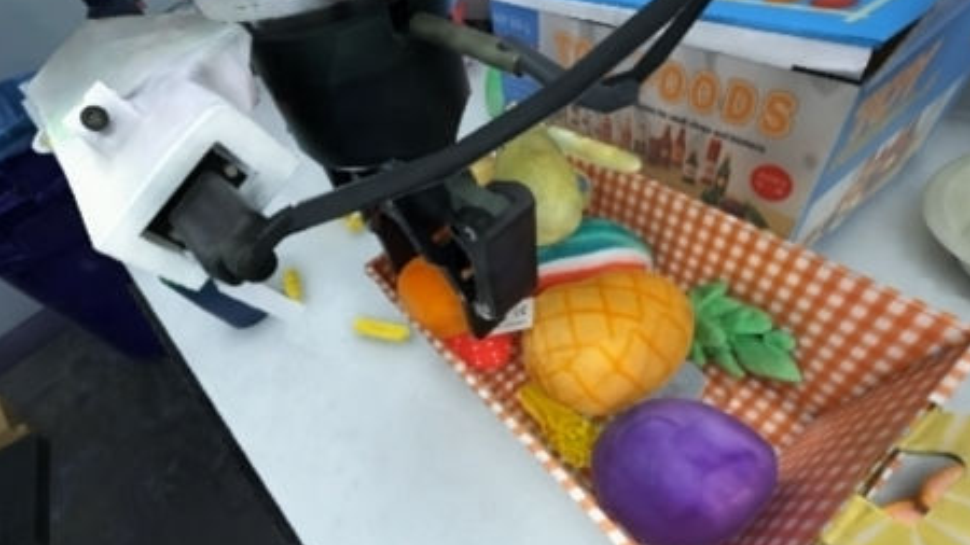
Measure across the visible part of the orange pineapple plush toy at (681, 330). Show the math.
Real size ≈ 13.5 cm
Opposite edges: (523, 356), (769, 316)
Size in pixels = √((769 − 523)² + (356 − 316)²) = 249 px
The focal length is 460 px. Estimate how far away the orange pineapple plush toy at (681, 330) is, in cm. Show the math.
Distance = focal length × real size ÷ size in pixels = 460 × 13.5 ÷ 249 = 24.9 cm
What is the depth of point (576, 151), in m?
0.282
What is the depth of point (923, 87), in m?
0.279
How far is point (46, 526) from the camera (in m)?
0.444
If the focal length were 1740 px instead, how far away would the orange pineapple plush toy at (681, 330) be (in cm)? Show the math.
Distance = focal length × real size ÷ size in pixels = 1740 × 13.5 ÷ 249 = 94.3 cm
